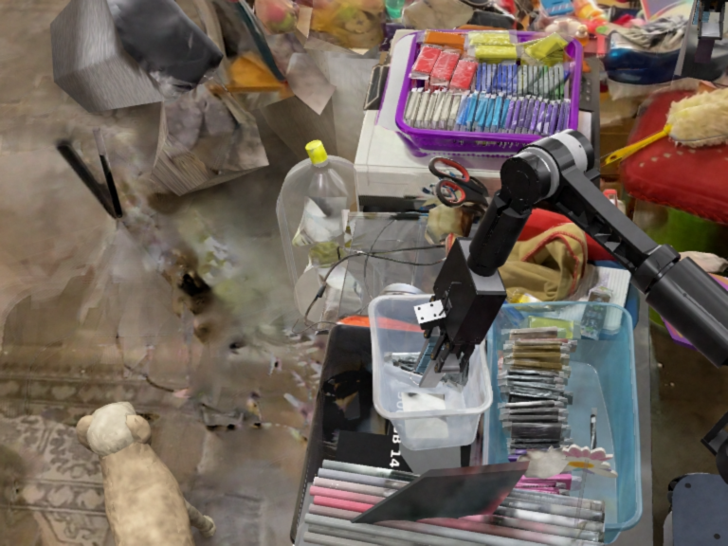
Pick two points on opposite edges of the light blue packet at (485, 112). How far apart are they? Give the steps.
Actual size: about 7.7 cm
Opposite edges: (458, 108), (506, 116)
Size in pixels = sqrt((506 - 458)^2 + (116 - 108)^2) = 49 px
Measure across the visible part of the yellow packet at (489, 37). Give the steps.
Actual size: about 7.8 cm
Opposite edges: (469, 38), (516, 36)
Size in pixels = sqrt((516 - 469)^2 + (38 - 36)^2) = 47 px
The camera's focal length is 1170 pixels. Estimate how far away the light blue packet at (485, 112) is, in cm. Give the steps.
Depth = focal length * actual size / size in pixels = 1170 * 7.7 / 49 = 183.9 cm
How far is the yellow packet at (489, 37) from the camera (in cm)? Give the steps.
Depth = focal length * actual size / size in pixels = 1170 * 7.8 / 47 = 194.2 cm
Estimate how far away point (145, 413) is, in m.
2.978
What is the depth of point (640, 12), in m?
3.009
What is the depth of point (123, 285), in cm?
325.6
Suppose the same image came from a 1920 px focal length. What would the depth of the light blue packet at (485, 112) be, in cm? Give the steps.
Depth = focal length * actual size / size in pixels = 1920 * 7.7 / 49 = 301.7 cm
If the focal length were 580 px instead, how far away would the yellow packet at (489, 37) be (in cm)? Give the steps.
Depth = focal length * actual size / size in pixels = 580 * 7.8 / 47 = 96.3 cm
